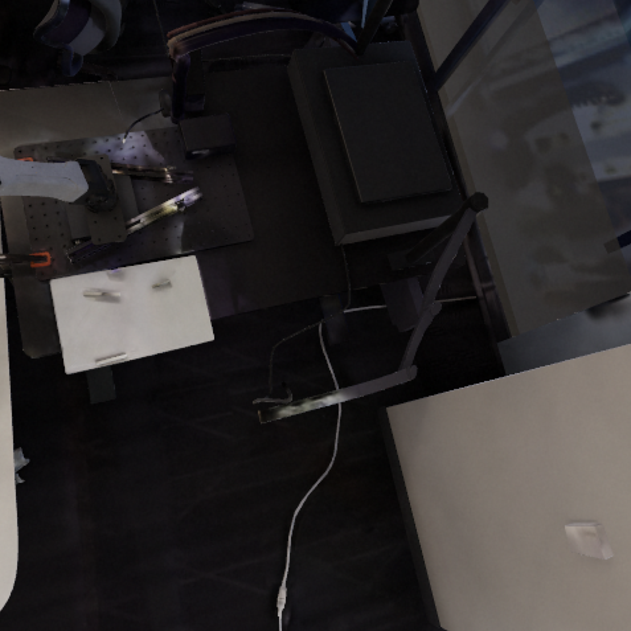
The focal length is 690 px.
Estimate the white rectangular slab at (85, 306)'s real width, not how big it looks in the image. 20 centimetres
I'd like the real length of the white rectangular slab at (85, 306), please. 30 centimetres
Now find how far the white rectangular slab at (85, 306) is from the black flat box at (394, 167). 75 centimetres
